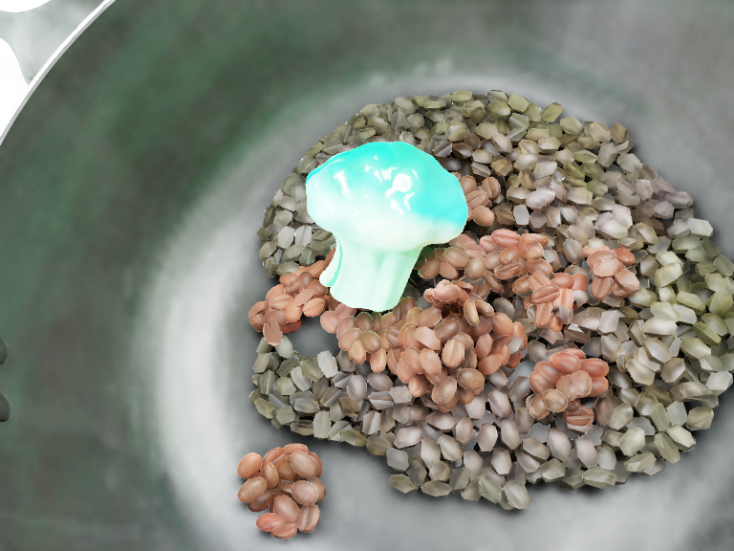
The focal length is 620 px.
(1) I need to know which is nearer the camera, the spot at pixel (171,163) or the green toy vegetable near (401,195).
Solution: green toy vegetable near (401,195)
(2) Camera distance of the beans near (636,421)? [mm]
Solution: 207
(3) Check: the spot at pixel (579,347) nearer than 400 mm to camera? True or false?
Solution: true
